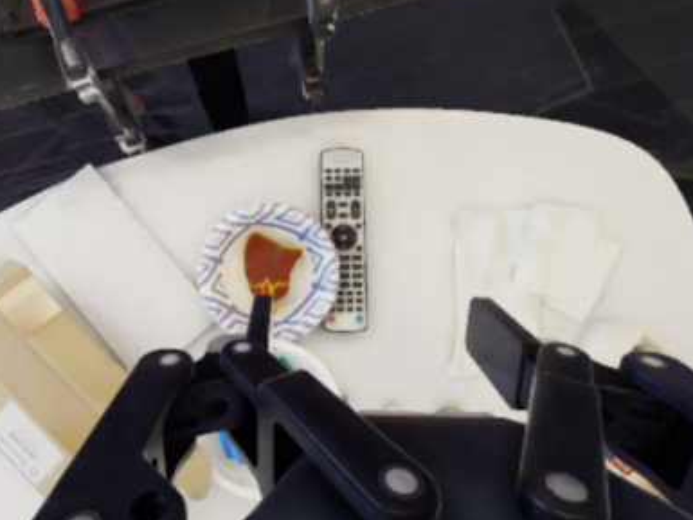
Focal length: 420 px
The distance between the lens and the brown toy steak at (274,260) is 46 cm.
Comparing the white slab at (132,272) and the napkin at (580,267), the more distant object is the napkin.
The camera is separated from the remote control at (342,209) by 47 cm.
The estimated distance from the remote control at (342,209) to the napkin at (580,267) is 29 cm.
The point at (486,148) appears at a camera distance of 53 cm.
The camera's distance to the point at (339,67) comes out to 125 cm.
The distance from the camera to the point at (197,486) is 39 cm.
